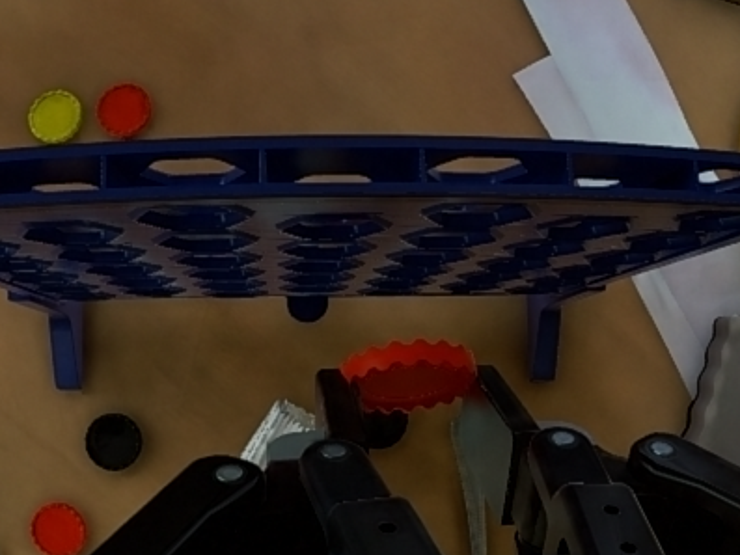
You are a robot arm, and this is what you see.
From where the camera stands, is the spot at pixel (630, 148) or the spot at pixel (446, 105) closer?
The spot at pixel (630, 148)
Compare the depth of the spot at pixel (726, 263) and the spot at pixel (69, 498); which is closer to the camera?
The spot at pixel (69, 498)
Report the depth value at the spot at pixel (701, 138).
44.0 cm
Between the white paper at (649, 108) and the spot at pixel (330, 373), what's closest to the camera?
The spot at pixel (330, 373)
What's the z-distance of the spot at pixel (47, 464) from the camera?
36.5 cm
